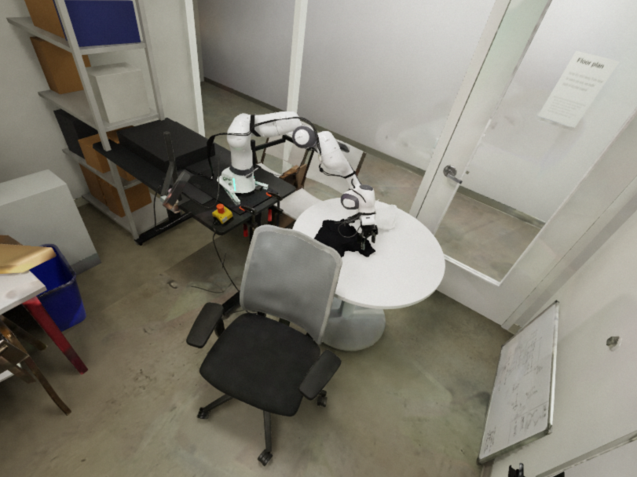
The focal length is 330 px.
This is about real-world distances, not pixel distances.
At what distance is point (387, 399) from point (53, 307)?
6.465 ft

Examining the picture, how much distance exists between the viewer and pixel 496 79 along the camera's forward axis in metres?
1.736

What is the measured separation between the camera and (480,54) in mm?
1722

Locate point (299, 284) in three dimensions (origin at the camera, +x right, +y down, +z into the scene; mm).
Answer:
(-84, 215, 1521)

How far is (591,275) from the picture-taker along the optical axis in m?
1.756

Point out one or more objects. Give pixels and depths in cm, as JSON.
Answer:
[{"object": "office chair", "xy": [300, 273], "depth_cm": 150.3}]

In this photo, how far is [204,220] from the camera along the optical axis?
1.684 m

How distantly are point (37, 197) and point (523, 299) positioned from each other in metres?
3.119

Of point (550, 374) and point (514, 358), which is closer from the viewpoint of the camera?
point (550, 374)

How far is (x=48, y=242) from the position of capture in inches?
80.09

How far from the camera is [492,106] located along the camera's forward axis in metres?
1.806

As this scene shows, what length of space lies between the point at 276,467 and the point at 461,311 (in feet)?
5.628

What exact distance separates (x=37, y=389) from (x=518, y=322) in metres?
3.022

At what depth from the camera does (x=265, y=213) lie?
3.090 metres

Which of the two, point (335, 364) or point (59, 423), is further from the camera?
point (59, 423)

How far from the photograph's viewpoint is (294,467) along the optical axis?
163.0 centimetres

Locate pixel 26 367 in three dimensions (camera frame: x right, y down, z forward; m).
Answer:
(-1.589, 0.705, 1.808)
